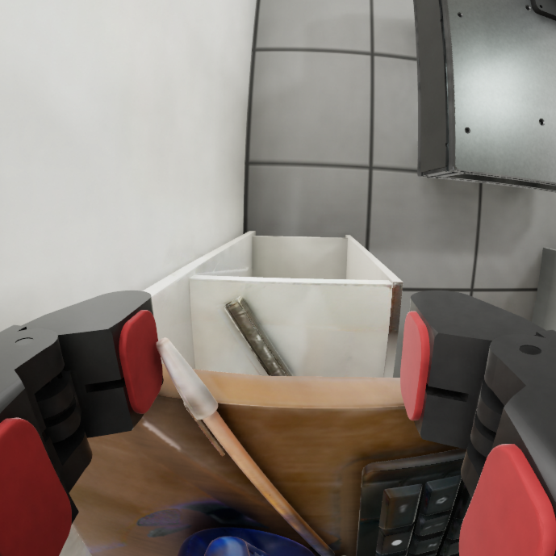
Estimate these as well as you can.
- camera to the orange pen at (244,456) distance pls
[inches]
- Approximately 5.3 in.
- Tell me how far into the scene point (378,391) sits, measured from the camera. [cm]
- Estimated at 14.4 cm.
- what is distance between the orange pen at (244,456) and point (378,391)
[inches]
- Close to 2.5 in.
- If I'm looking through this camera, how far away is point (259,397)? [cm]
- I'd estimate 14.3 cm.
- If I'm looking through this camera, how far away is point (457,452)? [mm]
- It's roughly 127 mm from the lens.
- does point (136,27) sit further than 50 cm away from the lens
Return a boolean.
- False
